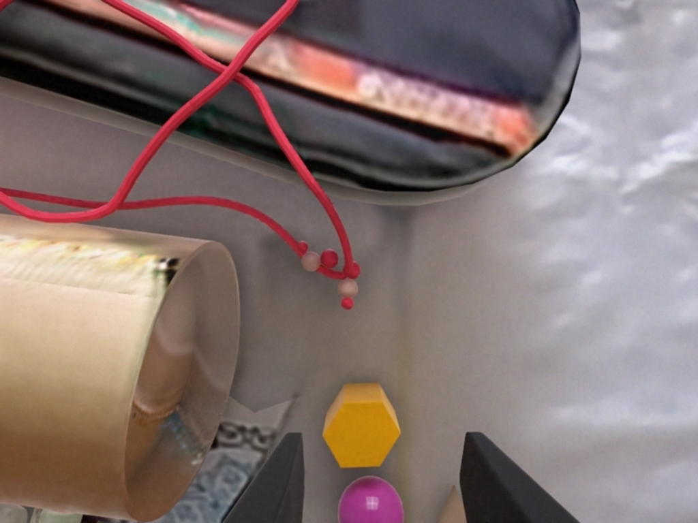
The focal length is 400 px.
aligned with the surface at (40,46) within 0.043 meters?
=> Nope
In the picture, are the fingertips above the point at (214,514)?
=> Yep
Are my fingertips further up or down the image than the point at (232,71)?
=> Down
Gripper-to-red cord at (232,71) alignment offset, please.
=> 0.029 meters left / 0.072 meters up
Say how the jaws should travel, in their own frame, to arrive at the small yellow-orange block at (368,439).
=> 0.001 meters left / 0.022 meters down / 0.024 meters forward
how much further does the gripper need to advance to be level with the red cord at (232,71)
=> 0.023 meters
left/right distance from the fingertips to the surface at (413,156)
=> 0.006 meters right
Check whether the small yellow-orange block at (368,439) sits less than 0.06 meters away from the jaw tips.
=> Yep
